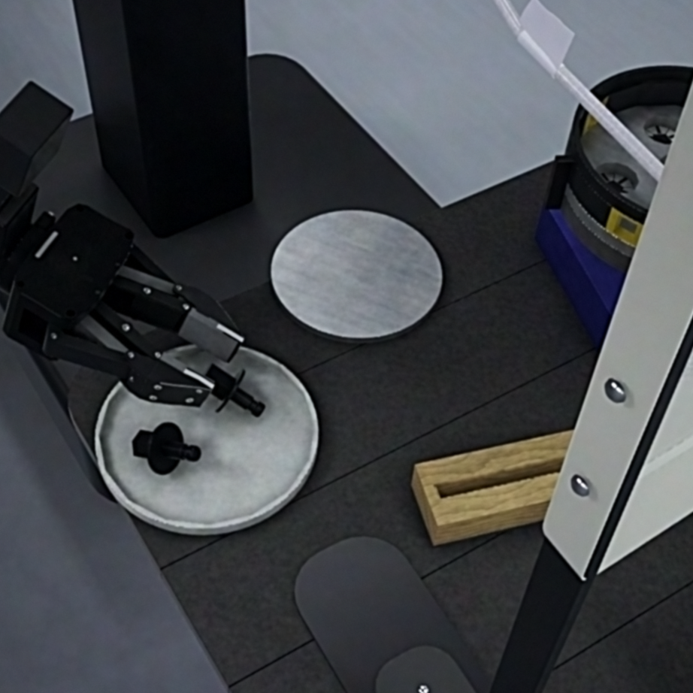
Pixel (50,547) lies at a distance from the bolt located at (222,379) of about 800 millimeters.
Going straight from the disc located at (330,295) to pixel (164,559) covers 229 millimeters.
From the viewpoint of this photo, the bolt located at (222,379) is 721 millimeters away.
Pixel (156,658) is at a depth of 1344 millimeters.
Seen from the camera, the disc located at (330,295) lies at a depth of 801 millimeters.
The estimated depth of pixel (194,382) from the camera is 686 millimeters.
